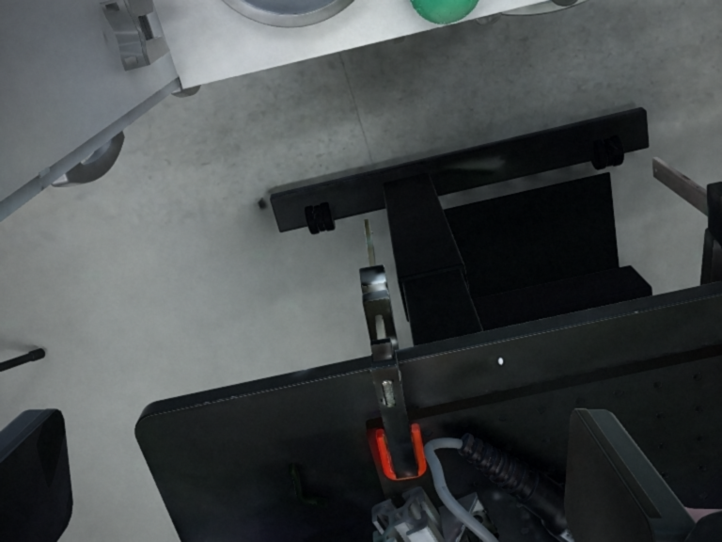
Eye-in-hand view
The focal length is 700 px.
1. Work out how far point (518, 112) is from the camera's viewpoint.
roughly 109.5 cm
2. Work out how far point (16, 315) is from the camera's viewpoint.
roughly 122.8 cm
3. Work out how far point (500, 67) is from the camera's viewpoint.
roughly 106.7 cm
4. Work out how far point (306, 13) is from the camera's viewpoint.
roughly 59.5 cm
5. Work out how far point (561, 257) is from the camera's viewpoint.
roughly 115.1 cm
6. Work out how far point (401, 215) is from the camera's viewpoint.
roughly 94.7 cm
